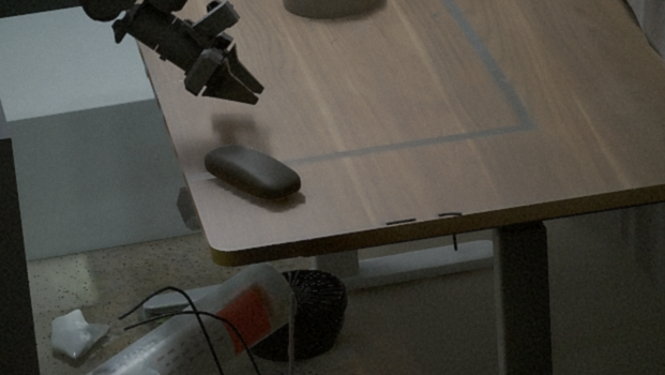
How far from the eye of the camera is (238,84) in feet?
14.570

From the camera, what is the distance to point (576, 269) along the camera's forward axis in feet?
19.510

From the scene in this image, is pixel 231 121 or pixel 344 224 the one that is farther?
pixel 231 121

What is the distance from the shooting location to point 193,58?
4463 millimetres

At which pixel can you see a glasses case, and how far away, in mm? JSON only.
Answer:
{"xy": [252, 162], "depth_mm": 4359}

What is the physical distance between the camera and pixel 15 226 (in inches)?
182.44

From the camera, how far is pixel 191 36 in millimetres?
4466

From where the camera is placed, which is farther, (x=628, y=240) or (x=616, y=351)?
(x=616, y=351)

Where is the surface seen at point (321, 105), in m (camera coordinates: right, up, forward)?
(-0.015, 0.116, 4.597)

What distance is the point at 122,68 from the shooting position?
6155 millimetres

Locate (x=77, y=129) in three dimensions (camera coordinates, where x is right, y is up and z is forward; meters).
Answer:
(-0.473, 0.108, 6.019)

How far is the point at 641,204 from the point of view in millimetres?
4363

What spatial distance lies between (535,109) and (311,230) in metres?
0.455

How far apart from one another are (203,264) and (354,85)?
57.69 inches

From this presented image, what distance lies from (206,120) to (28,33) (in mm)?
1813

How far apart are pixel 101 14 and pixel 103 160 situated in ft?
5.314

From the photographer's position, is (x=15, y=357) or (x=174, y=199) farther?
(x=174, y=199)

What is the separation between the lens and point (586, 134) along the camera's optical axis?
175.49 inches
